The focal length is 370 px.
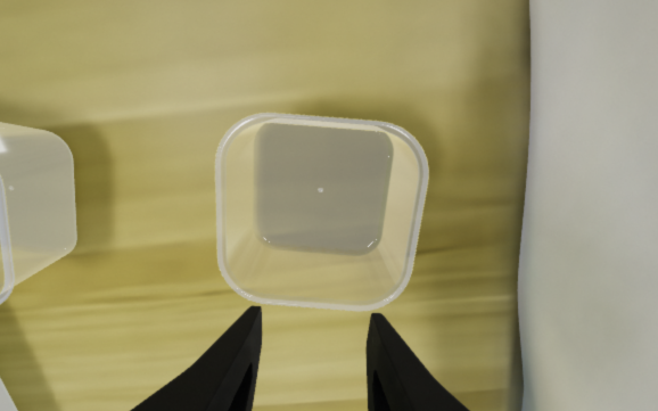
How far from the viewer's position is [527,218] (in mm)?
217

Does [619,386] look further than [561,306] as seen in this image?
No

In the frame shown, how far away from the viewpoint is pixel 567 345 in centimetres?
20.0

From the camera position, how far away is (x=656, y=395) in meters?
0.152

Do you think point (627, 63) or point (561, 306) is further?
point (561, 306)

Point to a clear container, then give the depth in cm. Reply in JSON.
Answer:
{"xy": [344, 181], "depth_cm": 21.3}

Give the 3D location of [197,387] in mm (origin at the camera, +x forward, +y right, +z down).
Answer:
(62, -23, 32)

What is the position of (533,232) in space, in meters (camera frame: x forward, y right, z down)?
(0.214, 0.116, 0.016)

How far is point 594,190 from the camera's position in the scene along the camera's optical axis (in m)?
0.167

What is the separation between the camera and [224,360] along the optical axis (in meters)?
0.072

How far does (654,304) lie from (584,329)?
0.045 m

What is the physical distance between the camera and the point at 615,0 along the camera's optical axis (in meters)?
0.138

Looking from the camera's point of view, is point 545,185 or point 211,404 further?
point 545,185

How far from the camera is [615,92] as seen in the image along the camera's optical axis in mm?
147

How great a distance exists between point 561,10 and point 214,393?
0.196 m

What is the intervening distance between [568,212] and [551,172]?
22 millimetres

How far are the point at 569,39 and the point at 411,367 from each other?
0.533ft

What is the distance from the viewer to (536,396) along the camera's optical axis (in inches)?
9.69
